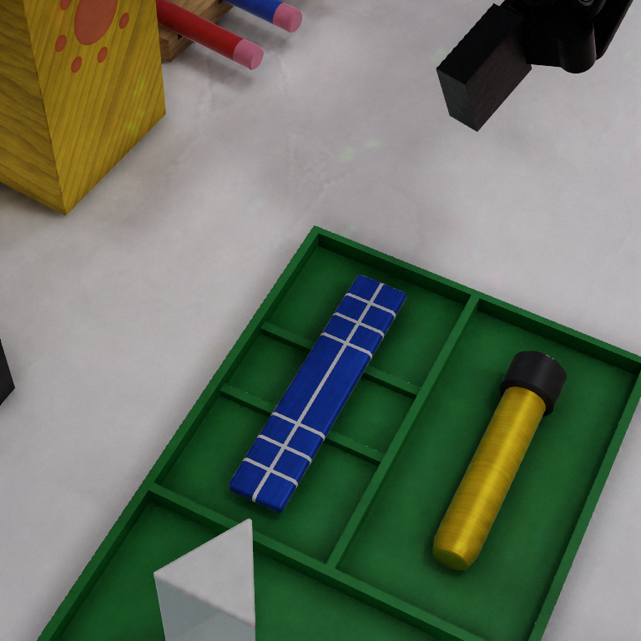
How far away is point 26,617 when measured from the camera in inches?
12.15

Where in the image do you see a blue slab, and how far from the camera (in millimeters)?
(268, 481), 322 millimeters

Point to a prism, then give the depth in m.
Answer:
(195, 587), 0.266 m

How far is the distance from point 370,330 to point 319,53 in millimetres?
128

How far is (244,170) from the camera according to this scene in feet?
1.31

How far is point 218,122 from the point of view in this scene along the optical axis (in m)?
0.41

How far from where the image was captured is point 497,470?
319mm

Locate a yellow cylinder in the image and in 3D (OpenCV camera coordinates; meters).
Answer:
[476, 502], at (0.040, 0.046, 0.314)

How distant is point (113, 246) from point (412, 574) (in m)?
0.14

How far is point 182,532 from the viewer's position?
32.0cm

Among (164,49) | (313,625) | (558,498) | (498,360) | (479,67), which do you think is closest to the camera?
(479,67)

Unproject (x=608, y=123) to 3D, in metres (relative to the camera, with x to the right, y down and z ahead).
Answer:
(0.098, -0.067, 0.418)

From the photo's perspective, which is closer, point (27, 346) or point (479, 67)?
point (479, 67)

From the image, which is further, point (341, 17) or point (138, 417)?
point (341, 17)

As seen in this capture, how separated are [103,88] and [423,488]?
153 millimetres

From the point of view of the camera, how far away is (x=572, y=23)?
10.15 inches

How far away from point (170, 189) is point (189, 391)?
0.254ft

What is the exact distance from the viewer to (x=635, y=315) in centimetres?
37.1

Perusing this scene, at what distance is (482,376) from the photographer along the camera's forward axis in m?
0.35

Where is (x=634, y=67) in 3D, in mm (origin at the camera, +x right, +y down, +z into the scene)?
(111, -89, 436)

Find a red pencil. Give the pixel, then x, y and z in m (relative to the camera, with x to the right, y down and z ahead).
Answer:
(229, 51), at (-0.030, -0.090, 0.412)
